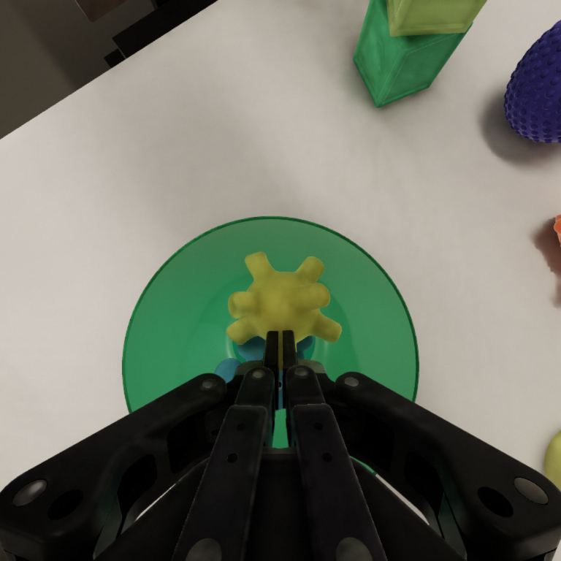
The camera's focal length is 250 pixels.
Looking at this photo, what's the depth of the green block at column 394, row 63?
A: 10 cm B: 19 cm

B: 19 cm

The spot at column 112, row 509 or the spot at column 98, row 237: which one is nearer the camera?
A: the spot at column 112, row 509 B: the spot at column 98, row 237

A: the spot at column 112, row 509

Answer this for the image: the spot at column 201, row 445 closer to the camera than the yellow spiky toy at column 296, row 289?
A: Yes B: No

A: Yes

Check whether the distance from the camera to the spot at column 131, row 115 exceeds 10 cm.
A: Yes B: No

A: Yes

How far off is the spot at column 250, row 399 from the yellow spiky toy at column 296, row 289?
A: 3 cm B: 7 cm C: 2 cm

B: 7 cm

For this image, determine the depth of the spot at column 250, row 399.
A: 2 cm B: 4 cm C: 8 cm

C: 8 cm

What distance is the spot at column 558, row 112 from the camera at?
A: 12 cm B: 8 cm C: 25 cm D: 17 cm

D: 17 cm

